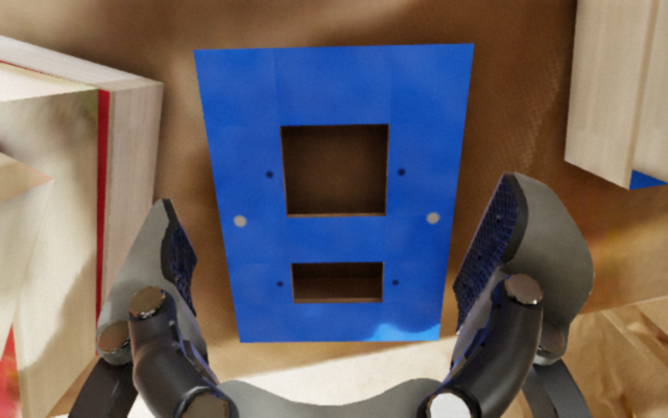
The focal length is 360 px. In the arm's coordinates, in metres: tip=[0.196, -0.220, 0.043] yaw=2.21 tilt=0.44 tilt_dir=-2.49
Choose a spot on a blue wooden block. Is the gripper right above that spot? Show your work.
Blue wooden block: at (380, 206)
Going straight down, the gripper lands at: (331, 169)
Gap right in the image ≈ 0.022 m
Gap up in the image ≈ -0.018 m
Image right, in the arm's axes = (cos(yaw), sin(yaw)) = (cos(2.21), sin(2.21)) = (-0.597, 0.803)
Image up, in the arm's axes = (-sin(yaw), cos(yaw)) = (-0.803, -0.597)
Move = gap right × image right + gap up × image up = 0.022 × (-0.597, 0.803) + (-0.018) × (-0.803, -0.597) = (0.001, 0.028) m
Target = tip + move = (0.196, -0.220) + (0.001, 0.028) = (0.197, -0.192) m
Distance to move = √(0.001² + 0.028²) = 0.028 m
Lined up (within 0.02 m)? 0.028 ≥ 0.02, so no
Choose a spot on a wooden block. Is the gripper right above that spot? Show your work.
Wooden block: at (598, 148)
Going straight down, the gripper lands at: (331, 169)
Gap right in the image ≈ 0.100 m
Gap up in the image ≈ 0.012 m
Image right, in the arm's axes = (cos(yaw), sin(yaw)) = (cos(2.21), sin(2.21)) = (-0.597, 0.803)
Image up, in the arm's axes = (-sin(yaw), cos(yaw)) = (-0.803, -0.597)
Move = gap right × image right + gap up × image up = 0.100 × (-0.597, 0.803) + 0.012 × (-0.803, -0.597) = (-0.069, 0.073) m
Target = tip + move = (0.196, -0.220) + (-0.069, 0.073) = (0.127, -0.147) m
Distance to move = √((-0.069)² + 0.073²) = 0.100 m
Lined up (within 0.02 m)? 0.100 ≥ 0.02, so no
